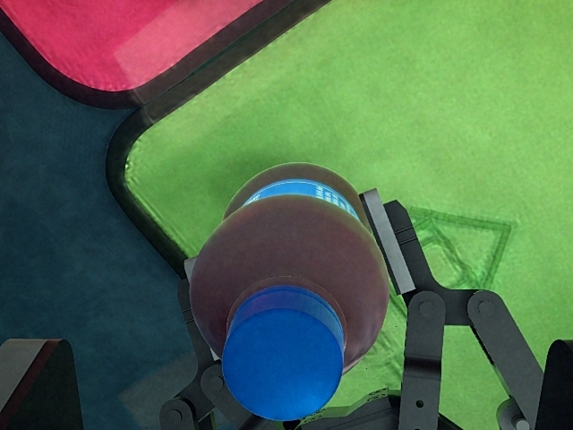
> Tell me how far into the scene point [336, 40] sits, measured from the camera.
Roughly 29.9 cm.
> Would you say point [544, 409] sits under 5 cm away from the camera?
no
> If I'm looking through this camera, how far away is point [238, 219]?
19.6 cm or so.
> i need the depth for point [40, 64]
Somewhere near 30.2 cm.
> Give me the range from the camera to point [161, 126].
Somewhere near 31.5 cm.
